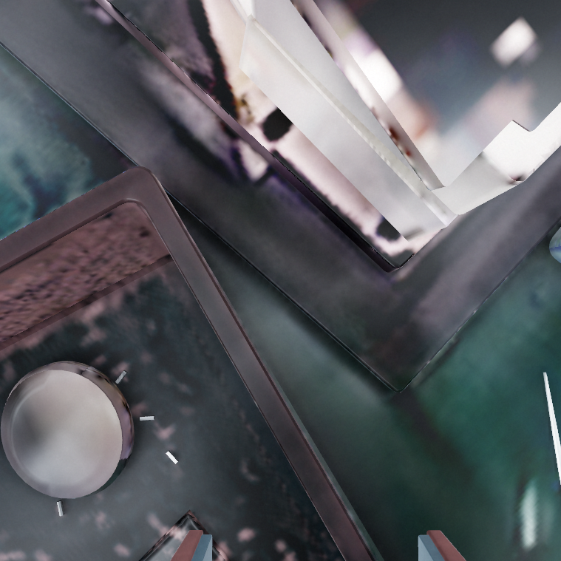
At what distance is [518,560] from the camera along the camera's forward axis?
191 millimetres

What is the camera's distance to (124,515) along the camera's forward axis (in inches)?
7.43

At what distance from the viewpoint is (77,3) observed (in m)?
0.204

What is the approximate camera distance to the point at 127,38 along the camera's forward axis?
0.663 ft

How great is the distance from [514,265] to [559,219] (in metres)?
0.029

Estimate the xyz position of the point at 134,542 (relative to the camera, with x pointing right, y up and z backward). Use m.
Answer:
(-0.062, -0.112, -0.188)

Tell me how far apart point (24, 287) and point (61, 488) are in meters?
0.080

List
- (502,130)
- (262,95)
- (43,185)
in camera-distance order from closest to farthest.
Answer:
(502,130), (262,95), (43,185)

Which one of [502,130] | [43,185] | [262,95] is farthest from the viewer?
[43,185]

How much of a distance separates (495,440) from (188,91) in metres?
0.208

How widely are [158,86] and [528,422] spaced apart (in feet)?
0.733

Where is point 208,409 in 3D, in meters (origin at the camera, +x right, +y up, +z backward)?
(-0.031, -0.057, -0.193)

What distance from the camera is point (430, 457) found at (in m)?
0.195

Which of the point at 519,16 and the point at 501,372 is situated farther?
the point at 501,372

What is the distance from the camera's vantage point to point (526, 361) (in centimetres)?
19.9

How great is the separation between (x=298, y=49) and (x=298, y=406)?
0.140 metres

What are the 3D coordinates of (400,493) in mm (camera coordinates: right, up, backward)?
(54, -95, -194)

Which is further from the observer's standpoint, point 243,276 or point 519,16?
point 243,276

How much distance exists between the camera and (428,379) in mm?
198

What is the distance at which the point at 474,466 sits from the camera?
0.195m

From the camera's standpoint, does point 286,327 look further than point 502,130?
Yes

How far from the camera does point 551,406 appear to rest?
195 mm

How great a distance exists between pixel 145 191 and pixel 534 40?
11.5 centimetres
